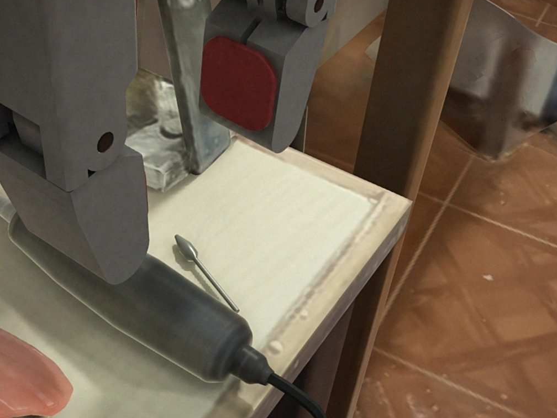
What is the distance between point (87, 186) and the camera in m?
0.207

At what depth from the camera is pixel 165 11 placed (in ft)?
1.076

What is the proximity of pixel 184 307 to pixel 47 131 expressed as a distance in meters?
0.113

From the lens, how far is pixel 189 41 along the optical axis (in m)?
0.347

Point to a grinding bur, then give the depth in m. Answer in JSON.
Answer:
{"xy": [185, 248], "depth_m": 0.341}

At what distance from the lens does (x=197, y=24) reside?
13.72 inches

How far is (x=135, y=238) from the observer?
0.240 m

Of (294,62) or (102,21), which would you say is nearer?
(102,21)

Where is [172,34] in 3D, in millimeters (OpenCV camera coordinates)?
(-44, -73, 335)

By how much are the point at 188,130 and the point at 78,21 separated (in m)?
0.193

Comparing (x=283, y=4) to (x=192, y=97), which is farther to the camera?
(x=192, y=97)

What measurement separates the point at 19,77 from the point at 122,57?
0.079 feet

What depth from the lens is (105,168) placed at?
21.1 cm

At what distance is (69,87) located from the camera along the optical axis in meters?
0.182

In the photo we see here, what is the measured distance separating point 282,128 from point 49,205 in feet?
0.331

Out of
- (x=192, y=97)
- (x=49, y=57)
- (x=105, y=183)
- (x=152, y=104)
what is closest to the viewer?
(x=49, y=57)

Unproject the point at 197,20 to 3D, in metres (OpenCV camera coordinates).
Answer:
(-0.035, -0.082, 0.348)

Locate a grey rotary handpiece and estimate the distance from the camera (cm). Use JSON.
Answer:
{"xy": [155, 297], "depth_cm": 29.1}

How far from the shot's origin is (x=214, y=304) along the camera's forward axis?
0.958ft
